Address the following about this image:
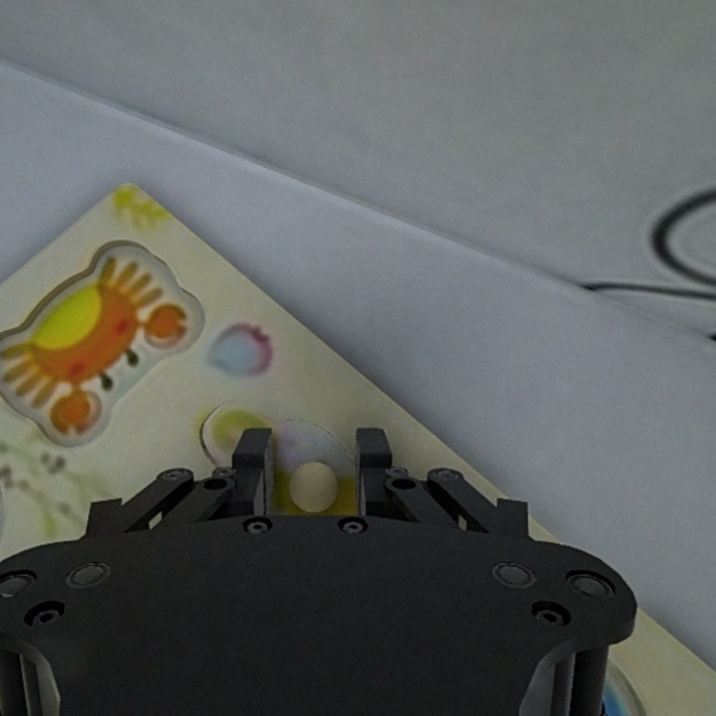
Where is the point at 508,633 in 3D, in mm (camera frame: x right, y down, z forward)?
(18, 33, 69)

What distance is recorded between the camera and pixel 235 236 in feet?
0.586

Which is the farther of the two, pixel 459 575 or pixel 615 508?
pixel 615 508

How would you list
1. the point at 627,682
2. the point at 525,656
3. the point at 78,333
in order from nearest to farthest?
the point at 525,656 < the point at 627,682 < the point at 78,333

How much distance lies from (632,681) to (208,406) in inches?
5.02

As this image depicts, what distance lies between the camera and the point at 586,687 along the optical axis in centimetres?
7.9

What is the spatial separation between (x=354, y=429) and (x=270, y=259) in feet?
0.206

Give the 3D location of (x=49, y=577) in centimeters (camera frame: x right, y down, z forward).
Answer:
(-4.3, 3.1, 7.6)

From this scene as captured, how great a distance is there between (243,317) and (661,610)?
0.140 meters

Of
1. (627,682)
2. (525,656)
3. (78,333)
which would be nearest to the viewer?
(525,656)

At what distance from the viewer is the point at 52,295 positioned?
163mm

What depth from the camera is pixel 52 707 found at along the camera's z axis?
0.064 m

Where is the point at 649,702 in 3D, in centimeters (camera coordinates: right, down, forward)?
(7.0, 8.3, 13.9)

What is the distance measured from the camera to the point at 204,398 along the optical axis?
15.5cm

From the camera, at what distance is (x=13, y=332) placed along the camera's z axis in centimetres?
16.0

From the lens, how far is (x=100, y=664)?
6.2 cm

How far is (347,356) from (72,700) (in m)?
0.121

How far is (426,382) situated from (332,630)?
0.349ft

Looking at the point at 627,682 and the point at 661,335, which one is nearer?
the point at 627,682

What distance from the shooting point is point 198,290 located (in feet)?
0.537

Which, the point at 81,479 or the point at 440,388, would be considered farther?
the point at 440,388

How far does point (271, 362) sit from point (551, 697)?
4.30 inches

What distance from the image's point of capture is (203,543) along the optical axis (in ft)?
0.279
